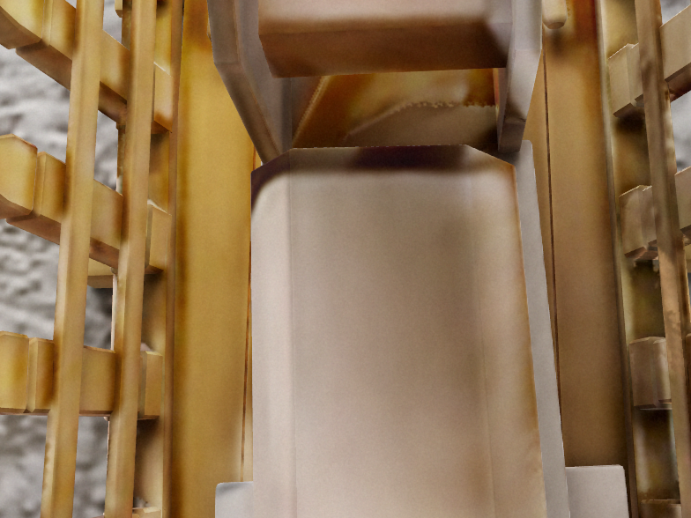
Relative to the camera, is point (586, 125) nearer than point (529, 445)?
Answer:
no
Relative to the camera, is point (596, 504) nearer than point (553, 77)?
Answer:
yes
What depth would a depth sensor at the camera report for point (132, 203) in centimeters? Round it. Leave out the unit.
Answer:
35
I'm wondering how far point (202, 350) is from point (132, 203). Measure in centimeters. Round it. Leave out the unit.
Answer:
6
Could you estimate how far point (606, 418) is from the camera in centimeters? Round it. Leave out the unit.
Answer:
36
